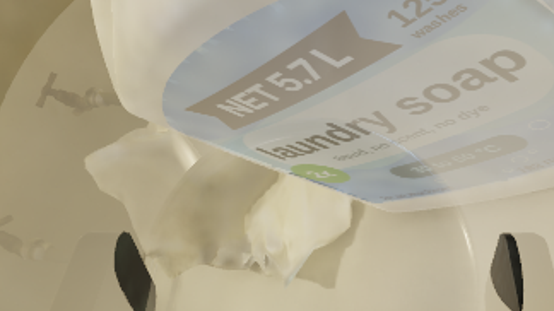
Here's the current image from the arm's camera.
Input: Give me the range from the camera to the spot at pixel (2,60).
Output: Approx. 88.0 centimeters.
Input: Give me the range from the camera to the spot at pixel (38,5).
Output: Approx. 91.2 centimeters.
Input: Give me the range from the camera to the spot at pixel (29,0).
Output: Approx. 90.7 centimeters.
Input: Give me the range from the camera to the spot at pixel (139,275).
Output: Approx. 10.6 centimeters.
